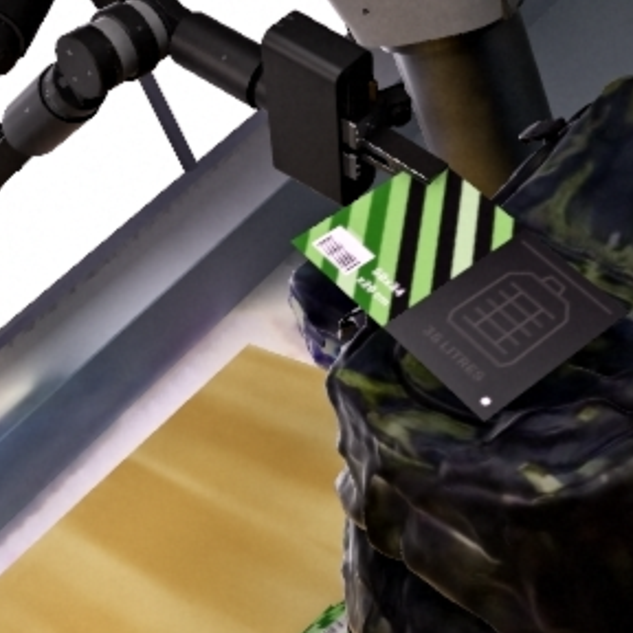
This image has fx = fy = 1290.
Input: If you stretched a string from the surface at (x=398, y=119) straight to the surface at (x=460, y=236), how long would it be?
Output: It's about 0.132 m.
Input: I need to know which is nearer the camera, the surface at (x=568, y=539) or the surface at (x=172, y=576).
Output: The surface at (x=568, y=539) is closest.
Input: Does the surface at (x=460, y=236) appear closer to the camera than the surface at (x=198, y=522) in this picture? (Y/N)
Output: Y.
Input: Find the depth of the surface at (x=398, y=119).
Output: It's roughly 0.994 m from the lens.
